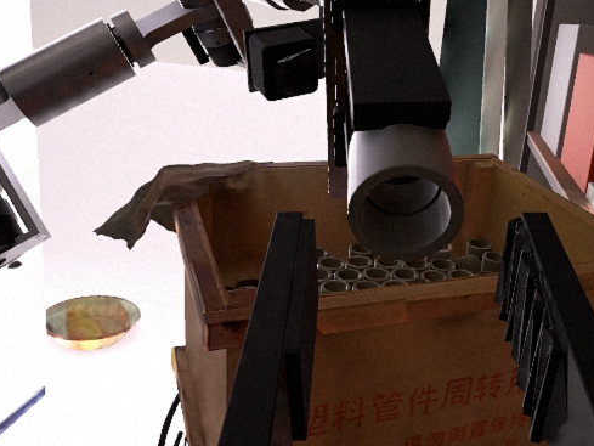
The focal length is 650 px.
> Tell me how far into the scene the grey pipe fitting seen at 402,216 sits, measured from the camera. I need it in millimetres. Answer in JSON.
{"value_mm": 200}
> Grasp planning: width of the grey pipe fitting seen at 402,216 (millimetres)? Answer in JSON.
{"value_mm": 30}
